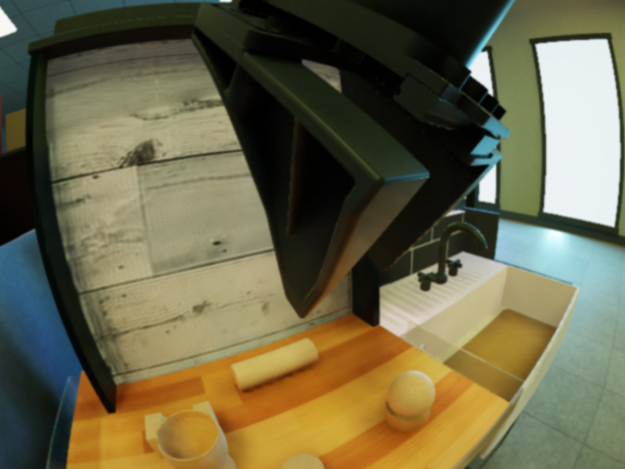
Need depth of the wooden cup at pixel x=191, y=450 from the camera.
about 0.145 m
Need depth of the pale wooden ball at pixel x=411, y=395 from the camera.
about 0.183 m
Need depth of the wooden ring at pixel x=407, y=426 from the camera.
about 0.186 m
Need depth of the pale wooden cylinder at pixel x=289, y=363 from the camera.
about 0.265 m
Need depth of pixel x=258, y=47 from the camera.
about 0.062 m
